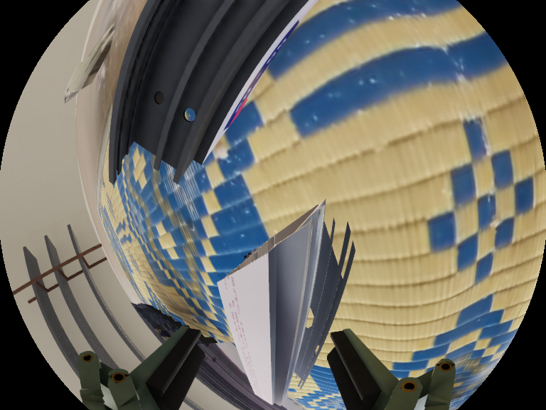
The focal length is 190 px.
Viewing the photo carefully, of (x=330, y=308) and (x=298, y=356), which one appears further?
(x=298, y=356)

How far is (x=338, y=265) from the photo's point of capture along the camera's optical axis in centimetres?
11.1

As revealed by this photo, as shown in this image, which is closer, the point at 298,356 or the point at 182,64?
the point at 182,64

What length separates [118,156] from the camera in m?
0.083

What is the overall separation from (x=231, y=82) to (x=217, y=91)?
1.3cm

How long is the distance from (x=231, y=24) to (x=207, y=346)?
1.124 ft

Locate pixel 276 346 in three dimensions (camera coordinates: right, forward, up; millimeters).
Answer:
(3, 104, -96)

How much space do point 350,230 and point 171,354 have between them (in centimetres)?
11.1

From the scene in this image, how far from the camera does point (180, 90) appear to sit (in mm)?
69

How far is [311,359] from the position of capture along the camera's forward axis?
0.158 metres

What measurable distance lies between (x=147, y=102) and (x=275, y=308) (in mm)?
131

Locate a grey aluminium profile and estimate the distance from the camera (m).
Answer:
(271, 332), 0.090 m

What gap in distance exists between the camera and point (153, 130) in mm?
89

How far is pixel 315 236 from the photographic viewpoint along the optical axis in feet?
0.277

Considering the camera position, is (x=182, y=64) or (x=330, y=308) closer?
(x=182, y=64)

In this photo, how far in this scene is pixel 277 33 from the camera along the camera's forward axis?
2.33 inches

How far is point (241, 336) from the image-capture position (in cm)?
11.0

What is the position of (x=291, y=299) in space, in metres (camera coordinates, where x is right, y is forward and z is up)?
(0.008, 0.080, -0.043)
